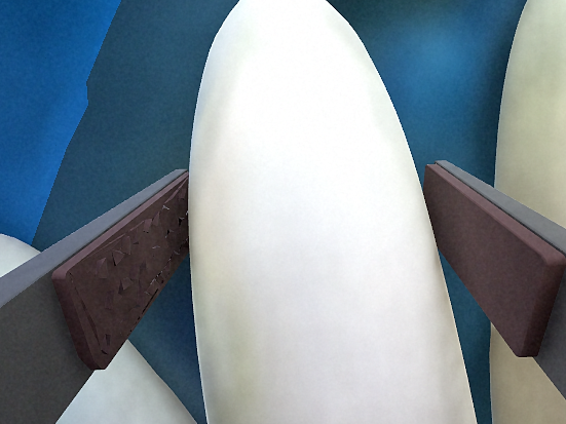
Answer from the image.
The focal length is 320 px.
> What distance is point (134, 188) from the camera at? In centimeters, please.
12.9 centimeters
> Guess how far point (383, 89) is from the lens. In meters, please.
0.081 meters
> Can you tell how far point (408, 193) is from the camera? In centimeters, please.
7.1 centimeters
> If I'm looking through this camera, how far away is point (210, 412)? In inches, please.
2.9 inches
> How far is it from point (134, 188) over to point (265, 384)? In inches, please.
3.7 inches
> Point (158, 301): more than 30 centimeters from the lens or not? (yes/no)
no
